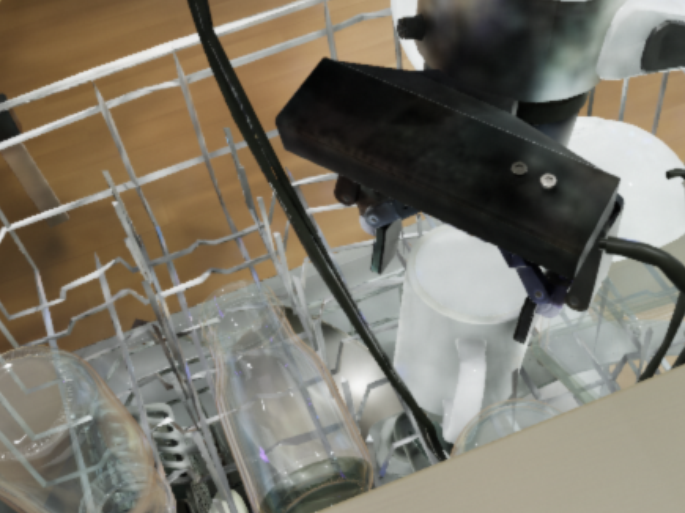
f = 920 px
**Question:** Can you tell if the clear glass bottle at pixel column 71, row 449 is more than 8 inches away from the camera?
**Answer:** Yes.

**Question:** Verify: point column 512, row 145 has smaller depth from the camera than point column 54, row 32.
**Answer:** Yes.

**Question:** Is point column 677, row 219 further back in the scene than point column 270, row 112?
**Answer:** No.

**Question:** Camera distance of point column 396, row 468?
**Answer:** 24.1 inches.

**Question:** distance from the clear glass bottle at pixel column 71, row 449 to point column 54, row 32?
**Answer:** 62.8 inches.

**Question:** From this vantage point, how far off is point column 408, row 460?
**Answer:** 24.1 inches.

